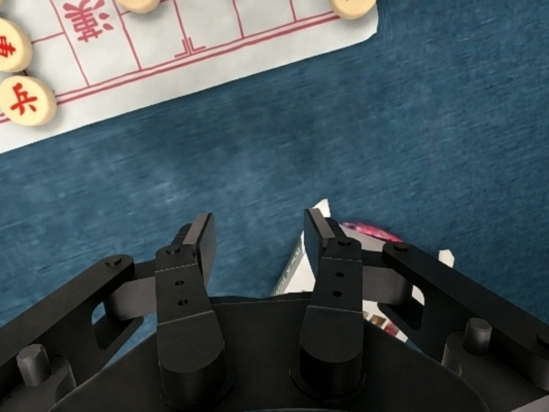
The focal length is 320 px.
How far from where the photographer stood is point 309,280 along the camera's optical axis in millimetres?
203

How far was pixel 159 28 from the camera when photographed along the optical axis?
171mm

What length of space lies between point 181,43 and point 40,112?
8.4 cm

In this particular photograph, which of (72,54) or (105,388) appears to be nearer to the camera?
(105,388)

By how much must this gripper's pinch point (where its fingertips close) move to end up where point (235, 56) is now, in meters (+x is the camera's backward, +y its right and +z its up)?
(-0.022, -0.015, 0.096)

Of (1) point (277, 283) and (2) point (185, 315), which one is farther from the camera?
(1) point (277, 283)

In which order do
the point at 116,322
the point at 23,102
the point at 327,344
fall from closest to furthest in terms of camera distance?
the point at 327,344, the point at 116,322, the point at 23,102

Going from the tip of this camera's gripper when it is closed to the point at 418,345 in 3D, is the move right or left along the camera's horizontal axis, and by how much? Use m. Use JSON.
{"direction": "right", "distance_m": 0.052}

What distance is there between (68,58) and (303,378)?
19.7cm

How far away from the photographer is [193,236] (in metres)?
0.13

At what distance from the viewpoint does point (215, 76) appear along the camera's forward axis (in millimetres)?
180

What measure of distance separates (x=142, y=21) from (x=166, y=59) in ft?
0.07

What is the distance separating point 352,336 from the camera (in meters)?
0.06

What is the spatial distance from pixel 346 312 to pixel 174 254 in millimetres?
66

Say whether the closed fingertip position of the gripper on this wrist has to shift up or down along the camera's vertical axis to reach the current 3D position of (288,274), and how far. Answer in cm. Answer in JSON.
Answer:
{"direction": "down", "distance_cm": 3.2}

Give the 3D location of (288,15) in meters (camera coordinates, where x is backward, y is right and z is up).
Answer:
(-0.172, 0.008, 0.102)

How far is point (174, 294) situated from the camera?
80 millimetres

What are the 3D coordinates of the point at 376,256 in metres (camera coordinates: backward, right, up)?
(-0.116, 0.037, -0.019)

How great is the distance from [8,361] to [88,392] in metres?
0.02

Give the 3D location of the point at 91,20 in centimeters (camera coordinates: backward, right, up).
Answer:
(-16.9, -9.6, 9.7)

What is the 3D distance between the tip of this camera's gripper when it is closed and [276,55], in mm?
100

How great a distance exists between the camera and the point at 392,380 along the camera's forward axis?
0.202 feet

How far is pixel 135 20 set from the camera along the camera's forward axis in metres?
0.17

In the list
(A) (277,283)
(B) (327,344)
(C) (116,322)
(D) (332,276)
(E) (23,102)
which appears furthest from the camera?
(A) (277,283)

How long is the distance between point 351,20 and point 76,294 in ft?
0.59

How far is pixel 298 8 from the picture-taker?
171mm

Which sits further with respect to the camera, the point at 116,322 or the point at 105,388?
the point at 116,322
